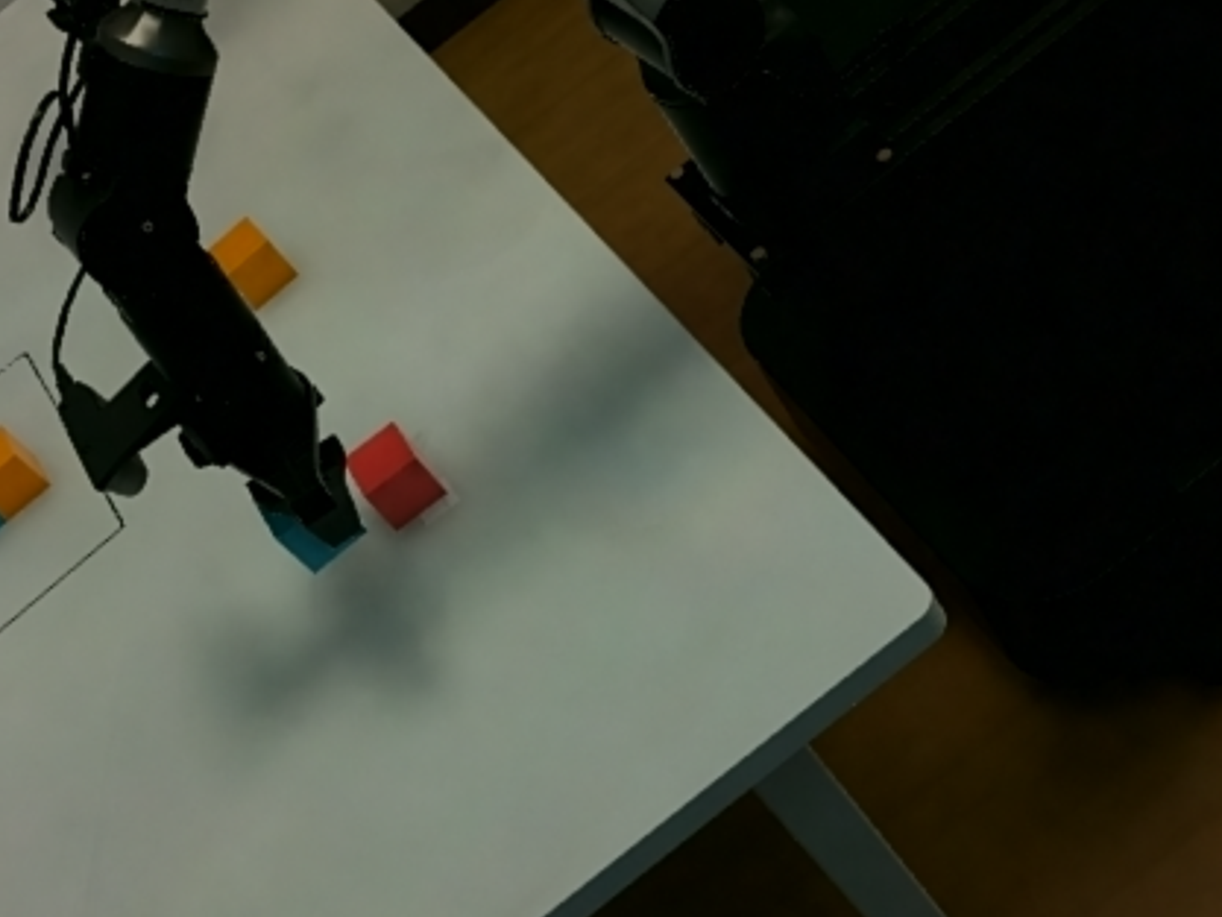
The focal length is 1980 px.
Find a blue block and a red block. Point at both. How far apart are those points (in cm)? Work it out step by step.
Blue block: at (309, 546), depth ≈ 112.4 cm
Red block: at (376, 461), depth ≈ 120.5 cm
Difference across the image ≈ 5.8 cm
Depth difference = 120.5 - 112.4 = 8.1 cm
Distance = √(difference across the image² + depth difference²) = √(5.8² + 8.1²) = 10.0 cm
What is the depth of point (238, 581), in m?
1.26
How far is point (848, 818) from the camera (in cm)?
115.0
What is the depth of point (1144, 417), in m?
1.59
